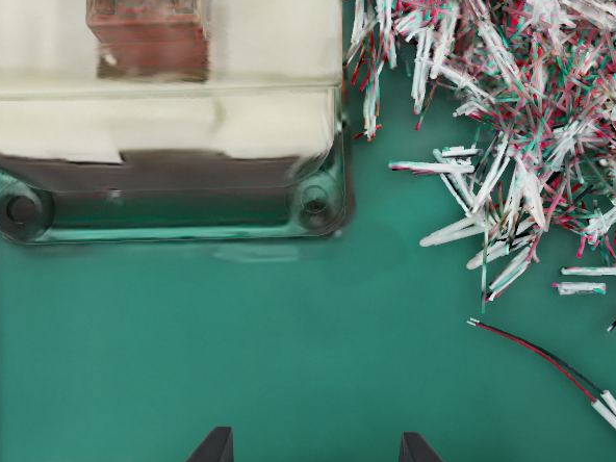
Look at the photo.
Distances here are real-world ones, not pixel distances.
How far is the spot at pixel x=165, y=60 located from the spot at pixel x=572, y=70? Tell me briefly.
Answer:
I get 0.126 meters.
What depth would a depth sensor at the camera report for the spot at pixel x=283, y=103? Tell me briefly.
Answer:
About 0.164 meters.
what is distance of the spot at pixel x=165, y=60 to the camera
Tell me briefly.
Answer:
Estimated at 0.158 meters.
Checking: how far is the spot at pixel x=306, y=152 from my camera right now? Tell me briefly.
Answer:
That's 0.169 meters.
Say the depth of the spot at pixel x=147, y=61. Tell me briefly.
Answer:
Depth: 0.158 meters.
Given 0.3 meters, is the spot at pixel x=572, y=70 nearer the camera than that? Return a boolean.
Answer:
true
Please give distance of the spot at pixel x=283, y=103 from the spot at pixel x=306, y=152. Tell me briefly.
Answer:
Around 0.015 meters.
